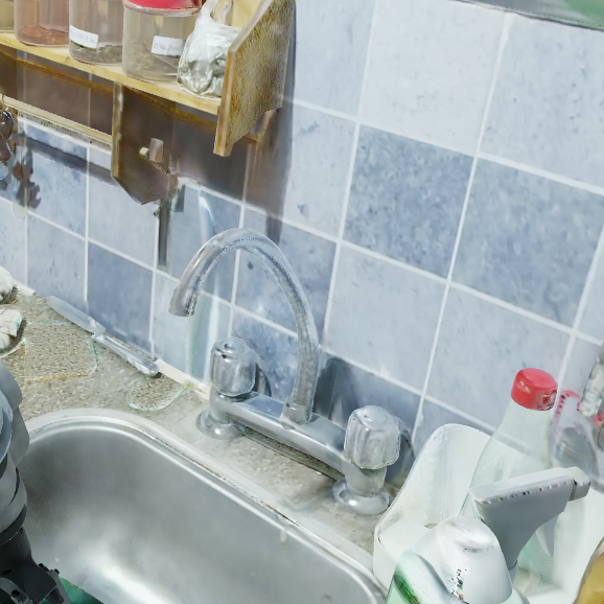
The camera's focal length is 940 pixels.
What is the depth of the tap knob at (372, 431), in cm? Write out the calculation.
True size ≈ 5.7 cm
Edges: (372, 405), (372, 469)
Apparent size = 469 − 405 = 64 px
Depth = focal length × true size / apparent size = 940 × 5.7 / 64 = 83.7 cm
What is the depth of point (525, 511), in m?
0.559
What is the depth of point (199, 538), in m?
0.924
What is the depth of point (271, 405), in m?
0.931
